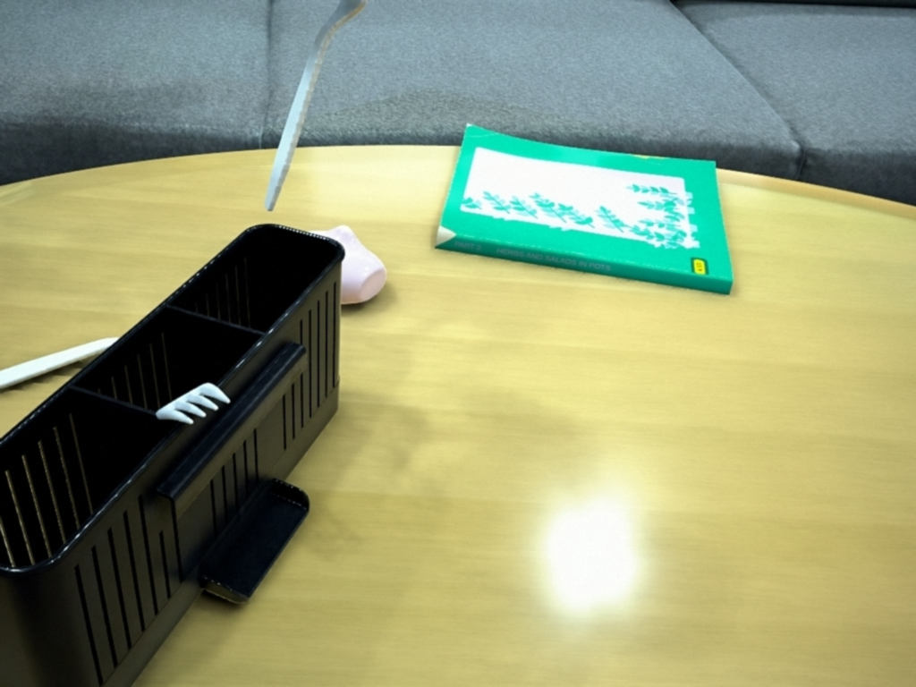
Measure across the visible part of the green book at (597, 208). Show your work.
Real size ≈ 22.9 cm
Edge pixels: (451, 185), (724, 228)
Size in pixels = √((724 - 451)² + (228 - 185)²) = 276 px
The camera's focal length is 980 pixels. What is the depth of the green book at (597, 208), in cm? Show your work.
Depth = focal length × real size / size in pixels = 980 × 22.9 / 276 = 81.3 cm
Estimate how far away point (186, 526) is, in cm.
44.5
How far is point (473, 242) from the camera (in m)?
0.755
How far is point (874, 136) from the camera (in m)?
1.321
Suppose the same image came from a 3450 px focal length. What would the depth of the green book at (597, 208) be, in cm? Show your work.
Depth = focal length × real size / size in pixels = 3450 × 22.9 / 276 = 286.2 cm
